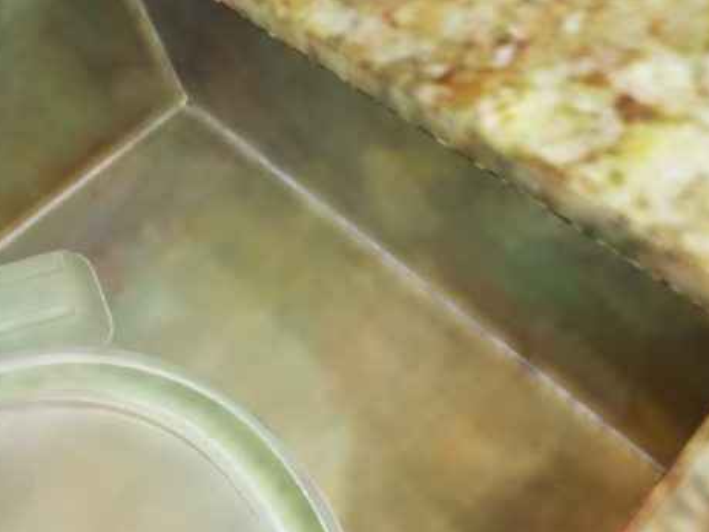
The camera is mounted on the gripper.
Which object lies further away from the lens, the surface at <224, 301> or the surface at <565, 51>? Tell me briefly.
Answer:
That's the surface at <224, 301>.
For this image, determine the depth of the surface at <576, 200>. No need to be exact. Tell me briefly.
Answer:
10 inches, roughly.
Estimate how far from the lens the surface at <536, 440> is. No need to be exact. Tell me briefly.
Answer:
Roughly 14 inches from the viewpoint.
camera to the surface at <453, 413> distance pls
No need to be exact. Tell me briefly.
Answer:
14 inches from the camera.
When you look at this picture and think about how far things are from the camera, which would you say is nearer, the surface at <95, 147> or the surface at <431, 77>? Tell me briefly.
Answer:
The surface at <431, 77> is closest.
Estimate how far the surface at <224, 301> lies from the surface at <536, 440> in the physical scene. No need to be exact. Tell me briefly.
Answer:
Somewhere around 7 inches.
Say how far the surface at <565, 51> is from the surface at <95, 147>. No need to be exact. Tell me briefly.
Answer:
I'd say 13 inches.
